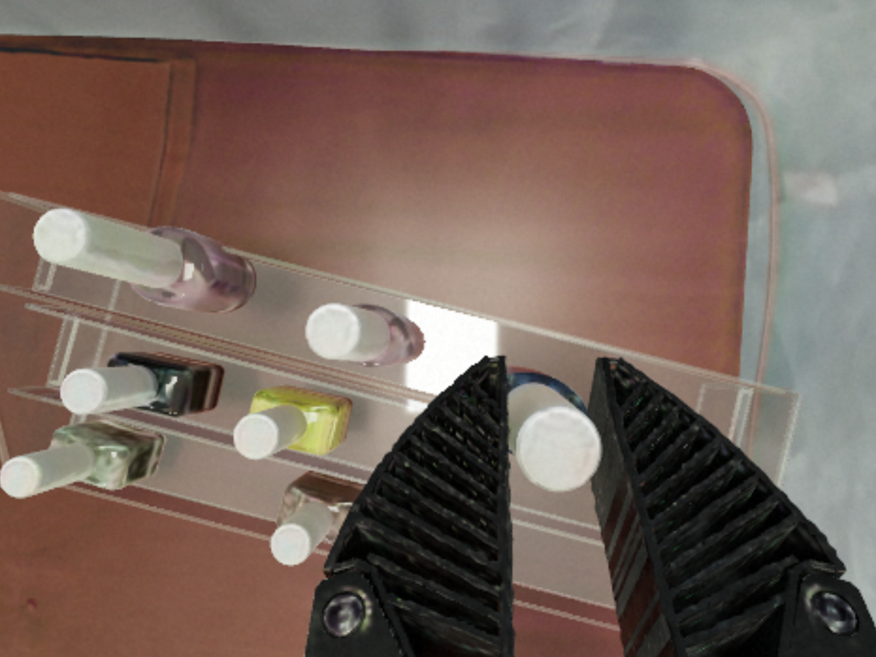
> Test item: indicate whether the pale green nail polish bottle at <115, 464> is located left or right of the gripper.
left
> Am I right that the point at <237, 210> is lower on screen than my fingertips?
no
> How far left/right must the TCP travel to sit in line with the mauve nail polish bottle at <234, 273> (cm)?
left by 10.7 cm
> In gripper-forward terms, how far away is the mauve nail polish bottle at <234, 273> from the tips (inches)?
3.7 in
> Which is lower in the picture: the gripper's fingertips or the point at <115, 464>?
the point at <115, 464>
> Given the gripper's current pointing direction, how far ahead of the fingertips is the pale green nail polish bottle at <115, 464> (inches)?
2.4 in
